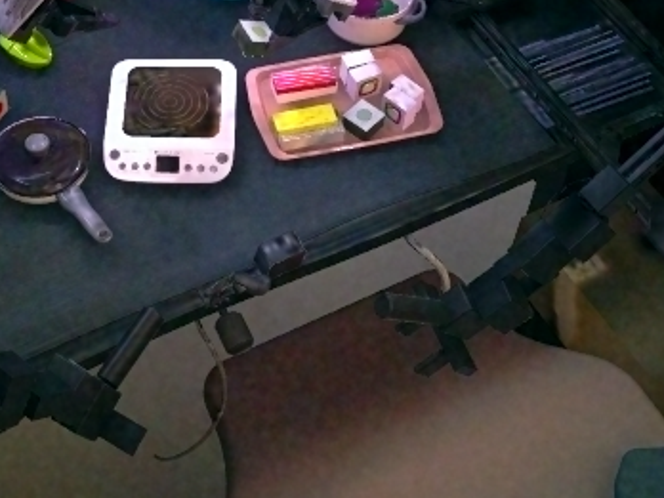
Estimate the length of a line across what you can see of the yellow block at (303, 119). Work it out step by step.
True span ≈ 7.7 cm
Endpoints: (273, 125), (335, 113)
Span in the image = sqrt((335 - 273)^2 + (125 - 113)^2) = 63 px
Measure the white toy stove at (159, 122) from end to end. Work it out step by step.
True span ≈ 15.1 cm
Endpoints: (107, 122), (234, 122)
Span in the image = 234 - 107 = 127 px
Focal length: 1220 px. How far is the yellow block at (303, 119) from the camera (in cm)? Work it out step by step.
Distance = focal length * true span / span in the image = 1220 * 7.7 / 63 = 149.1 cm
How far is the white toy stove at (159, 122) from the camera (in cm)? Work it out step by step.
Distance = focal length * true span / span in the image = 1220 * 15.1 / 127 = 145.1 cm
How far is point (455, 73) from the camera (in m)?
1.55
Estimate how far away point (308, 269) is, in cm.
138.1
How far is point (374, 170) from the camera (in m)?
1.45
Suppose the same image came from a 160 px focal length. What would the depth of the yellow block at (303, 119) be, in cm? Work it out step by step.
Distance = focal length * true span / span in the image = 160 * 7.7 / 63 = 19.6 cm
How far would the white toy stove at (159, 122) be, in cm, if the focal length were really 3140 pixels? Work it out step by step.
Distance = focal length * true span / span in the image = 3140 * 15.1 / 127 = 373.3 cm
